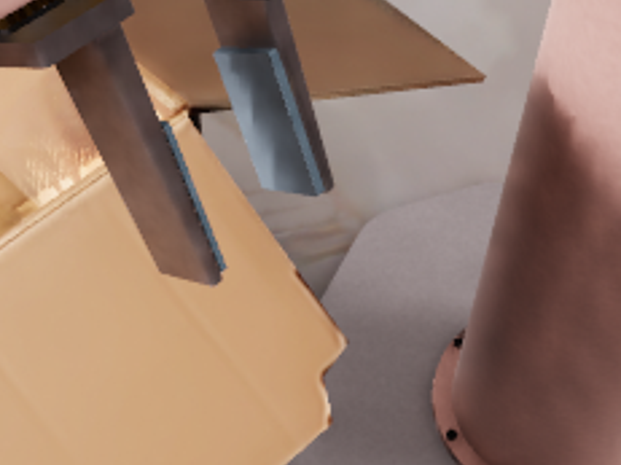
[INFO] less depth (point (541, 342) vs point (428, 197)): point (541, 342)
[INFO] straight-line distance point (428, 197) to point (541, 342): 42.9 cm
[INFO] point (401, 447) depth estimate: 110.0 cm
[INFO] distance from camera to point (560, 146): 72.9 cm
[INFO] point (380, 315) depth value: 118.0 cm
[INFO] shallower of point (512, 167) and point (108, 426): point (108, 426)
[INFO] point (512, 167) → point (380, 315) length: 38.5 cm
